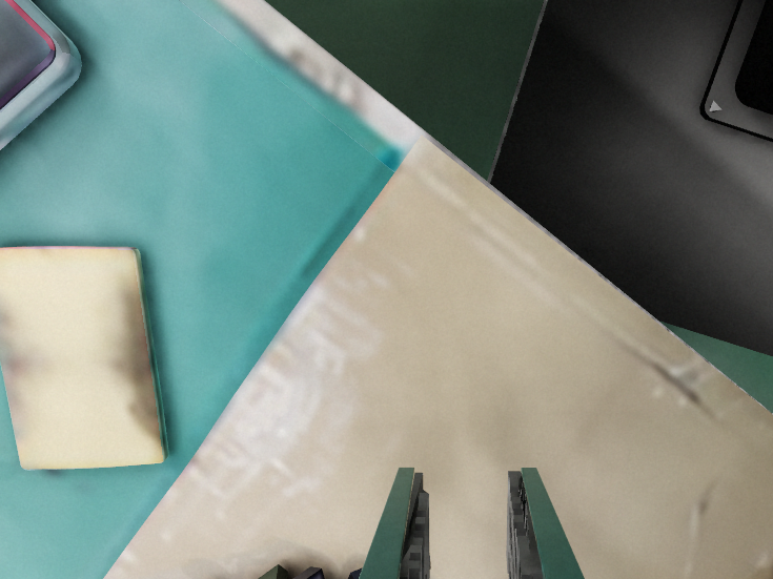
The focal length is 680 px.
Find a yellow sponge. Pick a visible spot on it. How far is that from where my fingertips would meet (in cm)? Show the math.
Where the fingertips would meet: at (467, 514), depth ≈ 16.9 cm
Yellow sponge: at (57, 394), depth ≈ 19.1 cm
Forward = object depth - fingertip depth = 19.1 - 16.9 = 2.2 cm
Right of the fingertips ≈ -11.6 cm
Down from the fingertips ≈ -2.8 cm
Straight-line distance = sqrt(forward^2 + right^2 + down^2) = sqrt(2.2^2 + (-11.6)^2 + (-2.8)^2) = 12.1 cm
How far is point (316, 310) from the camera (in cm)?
18.7
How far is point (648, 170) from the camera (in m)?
0.566
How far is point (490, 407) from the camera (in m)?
0.192
